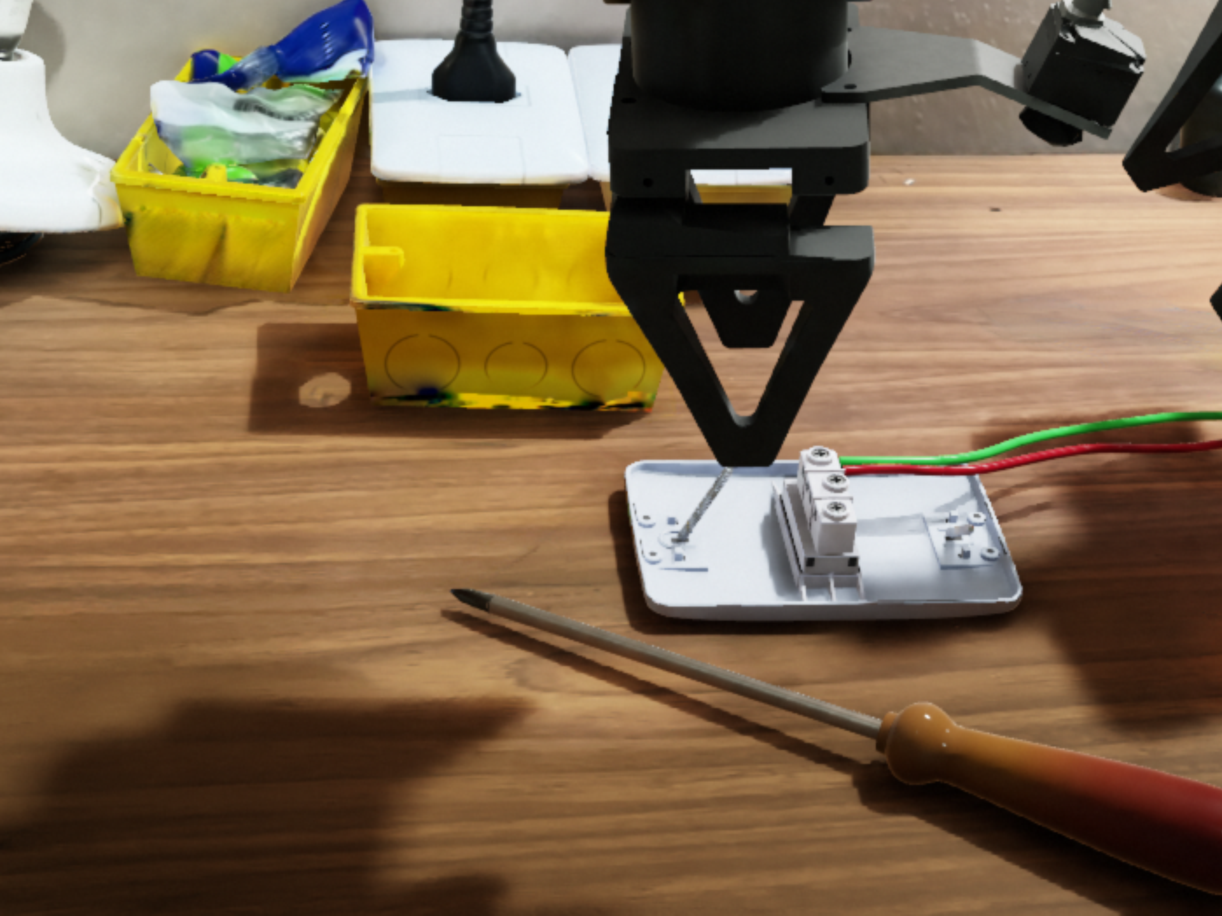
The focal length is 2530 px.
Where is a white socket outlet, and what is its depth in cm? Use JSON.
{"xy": [885, 537], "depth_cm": 83.5}
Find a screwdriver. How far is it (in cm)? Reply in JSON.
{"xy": [1079, 804], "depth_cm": 70.0}
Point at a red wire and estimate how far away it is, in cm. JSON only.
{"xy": [871, 471], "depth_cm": 83.0}
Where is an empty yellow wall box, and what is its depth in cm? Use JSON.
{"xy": [539, 305], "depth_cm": 86.0}
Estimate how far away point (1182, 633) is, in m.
0.810
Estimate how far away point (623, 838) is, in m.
0.695
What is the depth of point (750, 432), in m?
0.675
